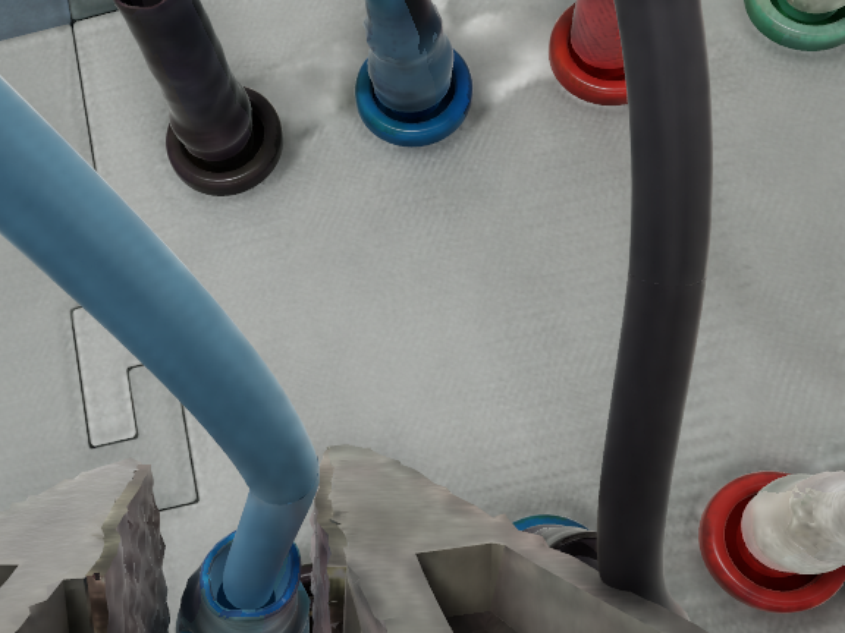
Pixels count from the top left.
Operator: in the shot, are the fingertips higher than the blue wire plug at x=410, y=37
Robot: No.
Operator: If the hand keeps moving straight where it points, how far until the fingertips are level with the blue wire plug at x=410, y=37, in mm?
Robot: 51 mm.
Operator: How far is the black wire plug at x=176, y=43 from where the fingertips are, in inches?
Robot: 2.0 in.
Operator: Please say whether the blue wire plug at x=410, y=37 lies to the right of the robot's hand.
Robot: Yes.
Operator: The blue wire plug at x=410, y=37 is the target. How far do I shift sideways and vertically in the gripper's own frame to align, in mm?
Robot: Right 16 mm, then up 24 mm.
